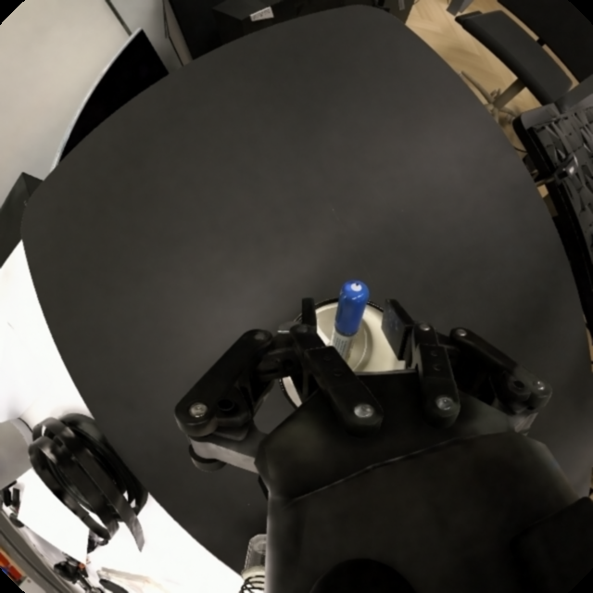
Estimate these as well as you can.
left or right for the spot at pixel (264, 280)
left
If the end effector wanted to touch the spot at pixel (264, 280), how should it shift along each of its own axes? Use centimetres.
left by 6.5 cm, then down by 1.7 cm, then forward by 10.4 cm
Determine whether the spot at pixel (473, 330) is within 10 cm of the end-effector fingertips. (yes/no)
no
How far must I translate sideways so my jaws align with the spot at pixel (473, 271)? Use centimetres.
right by 16.8 cm
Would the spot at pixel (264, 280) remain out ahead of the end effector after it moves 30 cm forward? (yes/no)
no
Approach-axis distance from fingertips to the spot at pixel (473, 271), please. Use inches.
4.3 in
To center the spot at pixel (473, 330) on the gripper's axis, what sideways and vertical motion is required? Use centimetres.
right by 17.1 cm, then down by 6.8 cm
